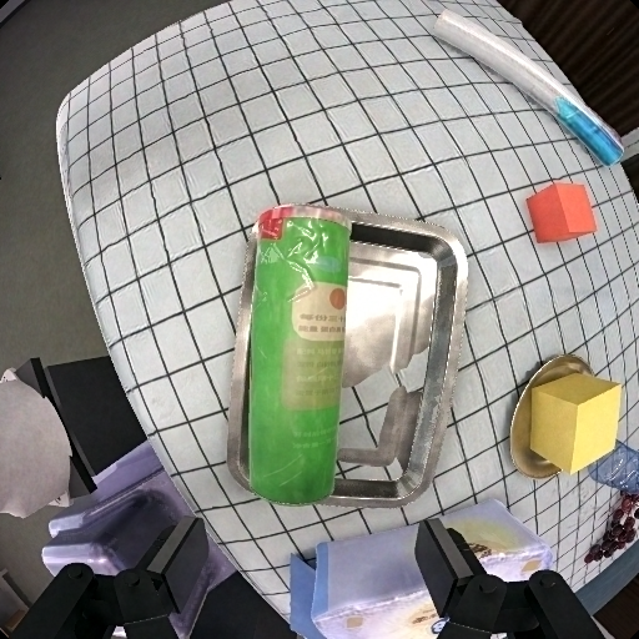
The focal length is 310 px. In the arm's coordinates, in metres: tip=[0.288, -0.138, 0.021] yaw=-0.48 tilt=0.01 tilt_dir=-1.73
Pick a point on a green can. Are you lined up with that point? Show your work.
Green can: at (297, 418)
Where the gripper would land: (314, 452)
Gap right in the image ≈ -0.011 m
Gap up in the image ≈ 0.025 m
Image right, in the arm's axes = (cos(yaw), sin(yaw)) = (cos(-0.48), sin(-0.48)) = (0.887, -0.462)
Image up, in the arm's axes = (-sin(yaw), cos(yaw)) = (0.462, 0.887)
Move = gap right × image right + gap up × image up = -0.011 × (0.887, -0.462) + 0.025 × (0.462, 0.887) = (0.002, 0.027) m
New position = tip + move = (0.288, -0.138) + (0.002, 0.027) = (0.290, -0.111) m
Length of the move = √(0.002² + 0.027²) = 0.027 m
Lined up (within 0.02 m)? 0.027 ≥ 0.02, so no
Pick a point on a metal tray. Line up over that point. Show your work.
Metal tray: at (381, 276)
Where the gripper would land: (314, 452)
Gap right in the image ≈ 0.055 m
Gap up in the image ≈ 0.124 m
Image right, in the arm's axes = (cos(yaw), sin(yaw)) = (cos(-0.48), sin(-0.48)) = (0.887, -0.462)
Image up, in the arm's axes = (-sin(yaw), cos(yaw)) = (0.462, 0.887)
Move = gap right × image right + gap up × image up = 0.055 × (0.887, -0.462) + 0.124 × (0.462, 0.887) = (0.106, 0.085) m
New position = tip + move = (0.288, -0.138) + (0.106, 0.085) = (0.394, -0.053) m
Length of the move = √(0.106² + 0.085²) = 0.136 m
Already lined up (within 0.02 m)? 0.136 ≥ 0.02, so no
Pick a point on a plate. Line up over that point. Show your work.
Plate: at (519, 443)
Where the gripper would land: (314, 452)
Gap right in the image ≈ 0.210 m
Gap up in the image ≈ -0.040 m (measured in the arm's xy plane; from this camera angle, the point appears above the landing spot)
Image right, in the arm's axes = (cos(yaw), sin(yaw)) = (cos(-0.48), sin(-0.48)) = (0.887, -0.462)
Image up, in the arm's axes = (-sin(yaw), cos(yaw)) = (0.462, 0.887)
Move = gap right × image right + gap up × image up = 0.210 × (0.887, -0.462) + (-0.040) × (0.462, 0.887) = (0.168, -0.133) m
New position = tip + move = (0.288, -0.138) + (0.168, -0.133) = (0.456, -0.271) m
Length of the move = √(0.168² + (-0.133)²) = 0.214 m
Already lined up (within 0.02 m)? 0.214 ≥ 0.02, so no
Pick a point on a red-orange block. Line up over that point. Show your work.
Red-orange block: at (567, 204)
Where the gripper would land: (314, 452)
Gap right in the image ≈ 0.230 m
Gap up in the image ≈ 0.194 m
Image right, in the arm's axes = (cos(yaw), sin(yaw)) = (cos(-0.48), sin(-0.48)) = (0.887, -0.462)
Image up, in the arm's axes = (-sin(yaw), cos(yaw)) = (0.462, 0.887)
Move = gap right × image right + gap up × image up = 0.230 × (0.887, -0.462) + 0.194 × (0.462, 0.887) = (0.294, 0.066) m
New position = tip + move = (0.288, -0.138) + (0.294, 0.066) = (0.582, -0.072) m
Length of the move = √(0.294² + 0.066²) = 0.301 m
Already lined up (within 0.02 m)? 0.301 ≥ 0.02, so no
